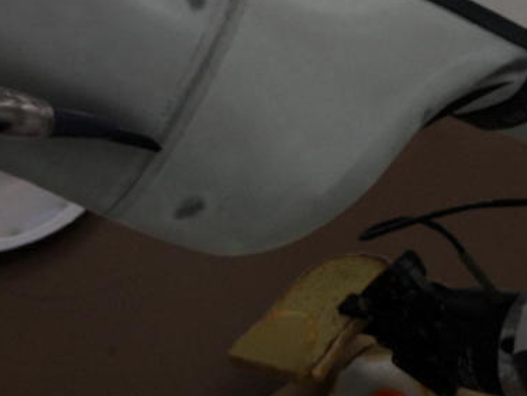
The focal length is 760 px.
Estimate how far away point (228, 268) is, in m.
0.86
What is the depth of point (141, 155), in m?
0.24
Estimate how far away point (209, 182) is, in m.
0.25
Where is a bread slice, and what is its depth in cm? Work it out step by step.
Pixel: (298, 314)
Endpoints: (265, 376), (379, 255)
Size in pixels = √((379 − 265)² + (376 − 255)²) = 166 px
Actual size ≈ 15.0 cm
Distance from the camera = focal length × actual size ÷ size in pixels = 760 × 15.0 ÷ 166 = 68.7 cm
